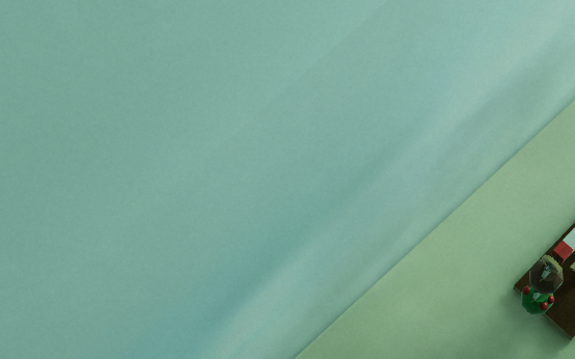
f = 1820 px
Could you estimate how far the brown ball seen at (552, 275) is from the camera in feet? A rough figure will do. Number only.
7
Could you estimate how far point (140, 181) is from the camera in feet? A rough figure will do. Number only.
5
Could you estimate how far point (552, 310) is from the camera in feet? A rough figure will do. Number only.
8
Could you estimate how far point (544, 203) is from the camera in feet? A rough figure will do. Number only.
8
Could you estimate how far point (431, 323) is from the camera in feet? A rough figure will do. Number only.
8
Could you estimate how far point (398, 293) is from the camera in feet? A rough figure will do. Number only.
8
